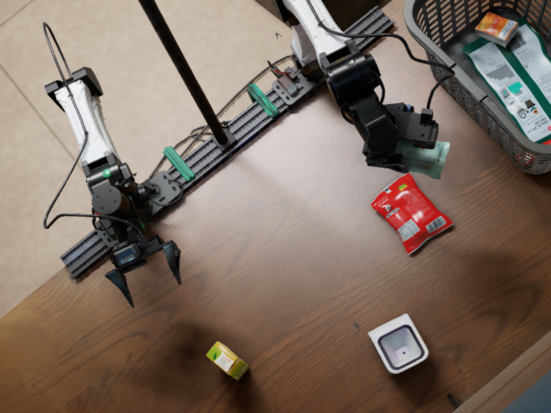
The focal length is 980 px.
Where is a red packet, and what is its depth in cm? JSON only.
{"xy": [417, 211], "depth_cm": 202.6}
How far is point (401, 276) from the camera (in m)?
2.021
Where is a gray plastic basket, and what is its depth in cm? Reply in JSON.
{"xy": [471, 84], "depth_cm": 182.4}
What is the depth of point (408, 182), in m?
2.056
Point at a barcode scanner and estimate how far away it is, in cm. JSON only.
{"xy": [395, 356], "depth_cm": 192.7}
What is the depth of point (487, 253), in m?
2.007
